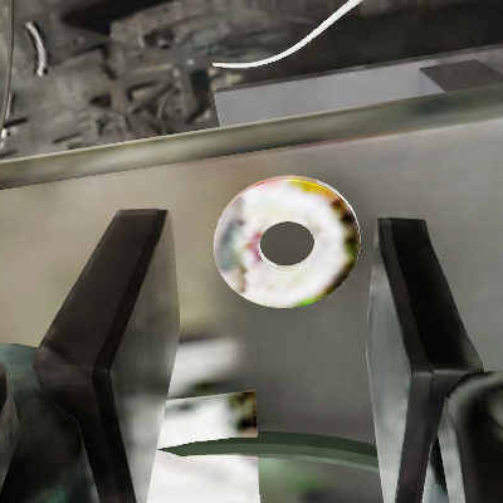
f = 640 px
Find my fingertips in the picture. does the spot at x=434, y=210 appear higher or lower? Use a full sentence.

The spot at x=434, y=210 is higher in the picture.

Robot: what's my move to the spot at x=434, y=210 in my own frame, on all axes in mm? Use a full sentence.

You'd move 25 mm to the right, 8 mm up and 7 mm forward.

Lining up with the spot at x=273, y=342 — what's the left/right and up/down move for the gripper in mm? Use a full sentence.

Move 1 mm to the right and 15 mm down to align with the spot at x=273, y=342.

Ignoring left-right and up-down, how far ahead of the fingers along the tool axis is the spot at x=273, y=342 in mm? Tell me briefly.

Close to 6 mm.

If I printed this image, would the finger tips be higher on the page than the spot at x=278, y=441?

Yes.

